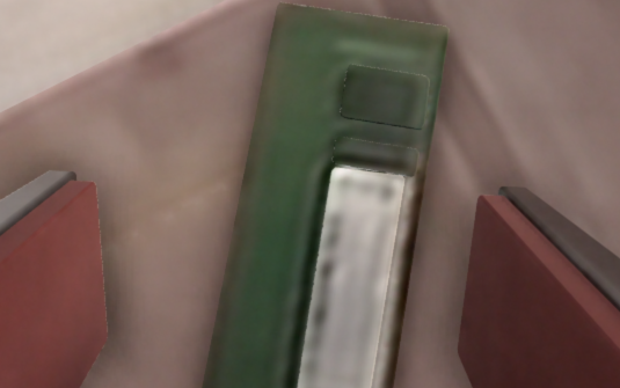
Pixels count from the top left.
the green memory module at pixel (340, 310) depth estimate: 9.3 cm
dist the green memory module at pixel (340, 310) to the spot at pixel (173, 300): 2.7 cm
camera-to-spot at pixel (351, 73) distance: 9.6 cm
the spot at pixel (286, 242) distance from lens: 9.4 cm
the spot at pixel (604, 117) camera depth: 10.1 cm
